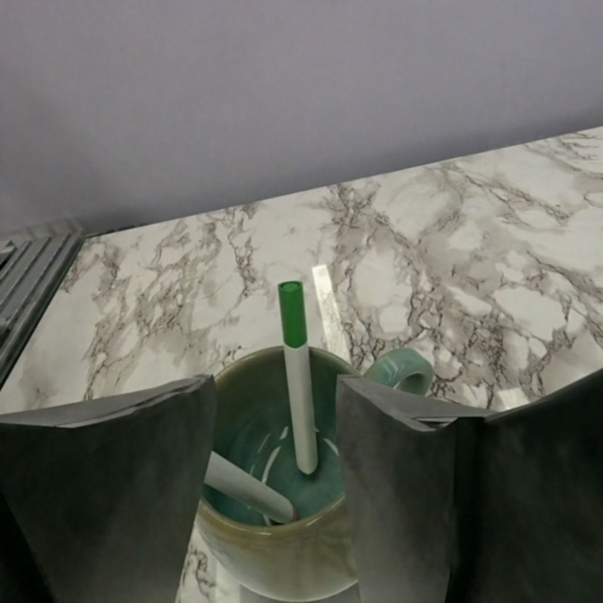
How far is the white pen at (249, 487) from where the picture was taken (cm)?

Estimated at 18.2 cm.

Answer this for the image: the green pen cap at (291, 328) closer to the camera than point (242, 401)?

Yes.

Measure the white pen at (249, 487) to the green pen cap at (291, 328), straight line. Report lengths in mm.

My estimate is 77 mm.

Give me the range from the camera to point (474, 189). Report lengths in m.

It's about 0.435 m away.

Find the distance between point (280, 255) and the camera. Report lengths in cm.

It's 41.5 cm away.

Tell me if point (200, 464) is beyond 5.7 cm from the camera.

Yes.

